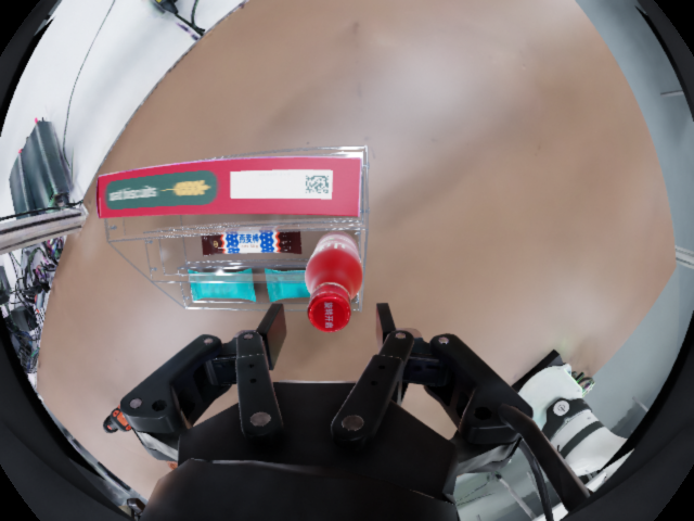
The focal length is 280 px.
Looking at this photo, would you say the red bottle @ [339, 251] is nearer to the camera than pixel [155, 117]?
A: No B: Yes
B
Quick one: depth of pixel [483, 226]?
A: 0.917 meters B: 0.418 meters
B
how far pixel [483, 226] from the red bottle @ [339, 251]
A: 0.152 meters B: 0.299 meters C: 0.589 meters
B
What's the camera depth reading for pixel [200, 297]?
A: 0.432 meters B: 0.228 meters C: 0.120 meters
A
